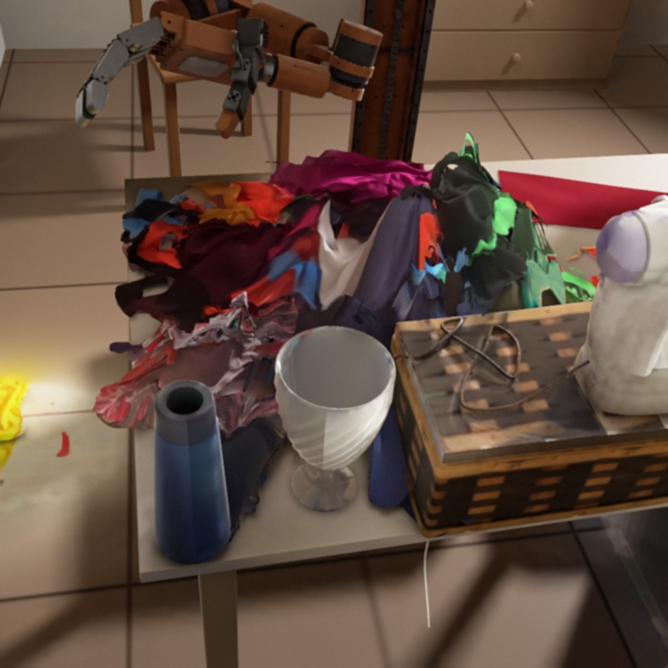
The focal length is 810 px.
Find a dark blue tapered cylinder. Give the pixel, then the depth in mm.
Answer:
(194, 492), 680 mm

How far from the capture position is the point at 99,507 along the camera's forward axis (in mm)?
1750

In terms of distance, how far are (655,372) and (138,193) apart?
2.530 feet

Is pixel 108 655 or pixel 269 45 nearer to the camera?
pixel 269 45

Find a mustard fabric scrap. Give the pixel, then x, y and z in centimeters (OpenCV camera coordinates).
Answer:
[232,194], at (-14.6, -20.1, 115.7)

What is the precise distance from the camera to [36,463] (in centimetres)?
182.4

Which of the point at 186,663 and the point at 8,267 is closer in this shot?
the point at 186,663

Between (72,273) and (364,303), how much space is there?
1577mm

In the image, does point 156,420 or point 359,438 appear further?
point 359,438

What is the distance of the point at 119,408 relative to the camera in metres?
0.87

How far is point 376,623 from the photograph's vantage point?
1599 millimetres

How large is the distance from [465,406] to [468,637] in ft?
3.34

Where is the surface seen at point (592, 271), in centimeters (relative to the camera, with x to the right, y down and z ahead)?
(36.1, -8.8, 112.6)

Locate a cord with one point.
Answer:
(448, 334)

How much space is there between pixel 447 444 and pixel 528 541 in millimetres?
1159

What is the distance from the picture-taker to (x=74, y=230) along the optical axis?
246.7 cm

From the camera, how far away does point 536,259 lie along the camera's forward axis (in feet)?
3.11

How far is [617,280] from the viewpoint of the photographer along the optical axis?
64.8 cm

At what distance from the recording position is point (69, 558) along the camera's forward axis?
5.436ft

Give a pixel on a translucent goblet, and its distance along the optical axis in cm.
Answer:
(336, 389), 78.5 cm

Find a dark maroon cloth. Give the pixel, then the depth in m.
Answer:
(207,267), 1.034 m

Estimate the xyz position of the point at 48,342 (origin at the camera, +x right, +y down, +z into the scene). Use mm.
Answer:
(-746, 23, 2107)
